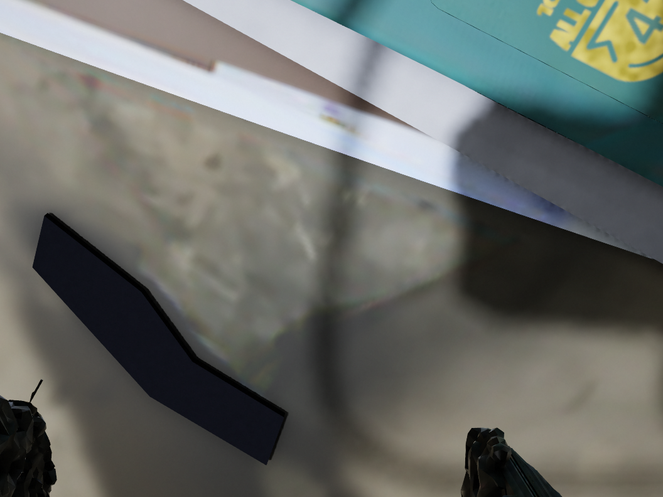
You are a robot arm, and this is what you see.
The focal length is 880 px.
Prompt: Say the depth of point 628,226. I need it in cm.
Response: 25 centimeters.

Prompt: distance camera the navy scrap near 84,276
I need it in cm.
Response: 27 centimeters.

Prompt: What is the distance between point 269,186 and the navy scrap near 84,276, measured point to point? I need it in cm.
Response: 7 centimeters.

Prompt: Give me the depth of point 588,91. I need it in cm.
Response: 20 centimeters.

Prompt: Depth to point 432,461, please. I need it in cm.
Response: 29 centimeters.

